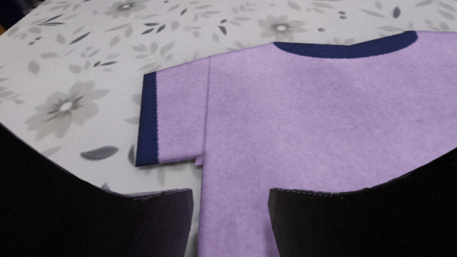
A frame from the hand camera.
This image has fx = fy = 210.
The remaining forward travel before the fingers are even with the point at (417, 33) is eighteen centimetres.
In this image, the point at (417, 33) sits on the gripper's right.
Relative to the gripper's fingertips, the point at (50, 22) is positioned twenty-eight centimetres left, seven centimetres up and thirty centimetres forward.
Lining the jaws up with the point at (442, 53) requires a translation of twenty-one centimetres right and four centimetres up.
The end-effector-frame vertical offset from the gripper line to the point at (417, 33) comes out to six centimetres up.
